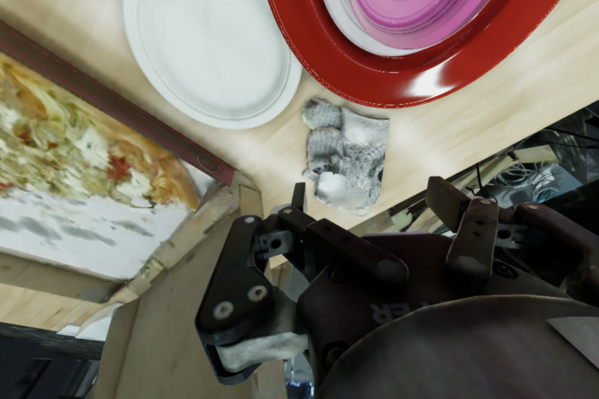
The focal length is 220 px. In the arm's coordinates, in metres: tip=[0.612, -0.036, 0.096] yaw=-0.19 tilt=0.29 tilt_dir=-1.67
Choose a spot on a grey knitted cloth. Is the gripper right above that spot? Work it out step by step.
Grey knitted cloth: pixel (333, 152)
Where the gripper would land: (339, 112)
Error right in the image ≈ -0.008 m
Error up in the image ≈ -0.052 m
Image right, in the arm's axes = (cos(yaw), sin(yaw)) = (cos(-0.19), sin(-0.19)) = (0.982, -0.189)
Image up, in the arm's axes = (-sin(yaw), cos(yaw)) = (0.189, 0.982)
Move = error right · image right + error up · image up = -0.008 · (0.982, -0.189) + (-0.052) · (0.189, 0.982) = (-0.018, -0.050) m
Target = tip + move = (0.612, -0.036) + (-0.018, -0.050) = (0.594, -0.086) m
Distance to move = √((-0.018)² + (-0.050)²) = 0.053 m
Lined up (within 0.02 m)? 0.053 ≥ 0.02, so no
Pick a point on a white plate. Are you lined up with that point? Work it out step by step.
White plate: pixel (194, 29)
Where the gripper would land: (339, 112)
Error right in the image ≈ -0.135 m
Error up in the image ≈ 0.090 m
Image right, in the arm's axes = (cos(yaw), sin(yaw)) = (cos(-0.19), sin(-0.19)) = (0.982, -0.189)
Image up, in the arm's axes = (-sin(yaw), cos(yaw)) = (0.189, 0.982)
Move = error right · image right + error up · image up = -0.135 · (0.982, -0.189) + 0.090 · (0.189, 0.982) = (-0.116, 0.114) m
Target = tip + move = (0.612, -0.036) + (-0.116, 0.114) = (0.496, 0.078) m
Distance to move = √((-0.116)² + 0.114²) = 0.163 m
Lined up (within 0.02 m)? 0.163 ≥ 0.02, so no
